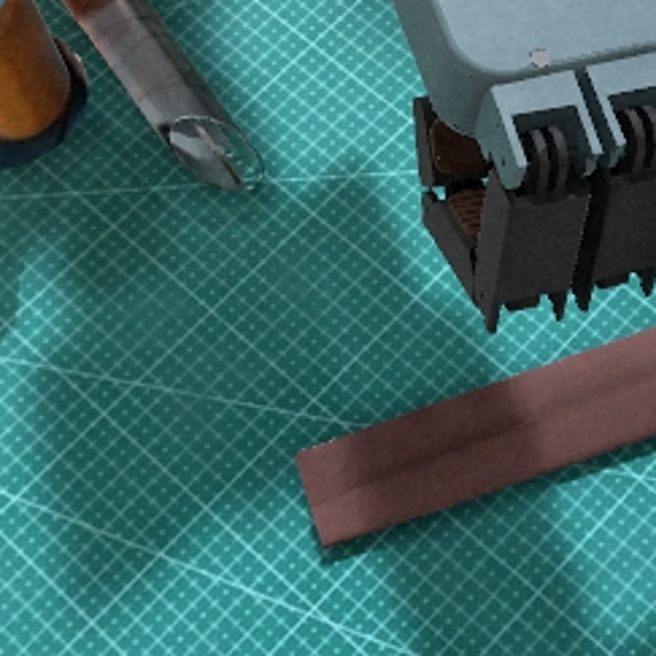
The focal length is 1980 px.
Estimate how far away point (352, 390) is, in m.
0.654
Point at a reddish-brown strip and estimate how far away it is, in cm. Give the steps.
Position in the image: (384, 479)
Edges: (516, 375), (550, 472)
Size in pixels = sqrt((550 - 516)^2 + (472 - 375)^2) = 103 px
Physical size ≈ 3.4 cm
Depth = focal length * physical size / size in pixels = 1980 * 3.4 / 103 = 65.4 cm
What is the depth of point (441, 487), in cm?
62.9
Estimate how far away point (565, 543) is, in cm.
62.5
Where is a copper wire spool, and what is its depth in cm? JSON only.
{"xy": [6, 55], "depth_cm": 66.3}
